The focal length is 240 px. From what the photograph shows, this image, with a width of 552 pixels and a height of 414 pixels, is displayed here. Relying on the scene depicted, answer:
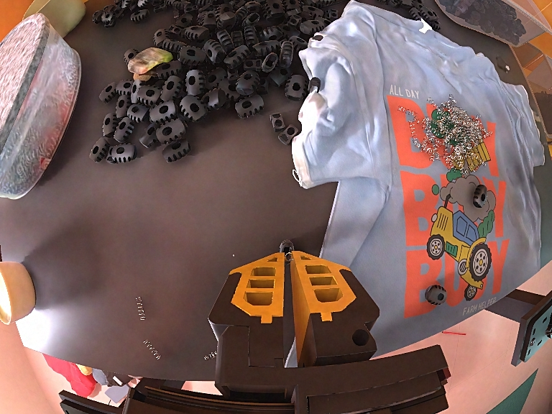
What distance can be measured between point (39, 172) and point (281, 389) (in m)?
0.26

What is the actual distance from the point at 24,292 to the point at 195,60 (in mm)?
283

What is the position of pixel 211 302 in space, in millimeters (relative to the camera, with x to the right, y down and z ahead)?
(-48, 70, 163)

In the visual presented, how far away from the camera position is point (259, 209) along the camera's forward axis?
0.17 metres

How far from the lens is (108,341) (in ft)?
0.52

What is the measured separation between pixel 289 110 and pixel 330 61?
5.0 centimetres

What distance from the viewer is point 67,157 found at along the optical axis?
0.547ft

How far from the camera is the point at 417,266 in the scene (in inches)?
6.50

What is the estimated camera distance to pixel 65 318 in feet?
0.52

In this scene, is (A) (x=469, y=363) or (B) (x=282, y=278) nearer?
(B) (x=282, y=278)

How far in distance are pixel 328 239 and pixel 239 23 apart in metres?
0.20

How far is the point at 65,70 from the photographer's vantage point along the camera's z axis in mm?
134

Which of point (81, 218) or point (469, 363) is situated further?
point (469, 363)

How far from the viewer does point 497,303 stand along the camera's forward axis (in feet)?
0.93

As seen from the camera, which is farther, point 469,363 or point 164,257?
point 469,363

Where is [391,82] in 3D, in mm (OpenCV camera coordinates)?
(100, -108, 170)

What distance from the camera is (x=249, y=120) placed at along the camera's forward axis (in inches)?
6.74

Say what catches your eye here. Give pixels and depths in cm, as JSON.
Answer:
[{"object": "dark grey housing", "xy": [286, 52], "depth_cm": 14.9}]
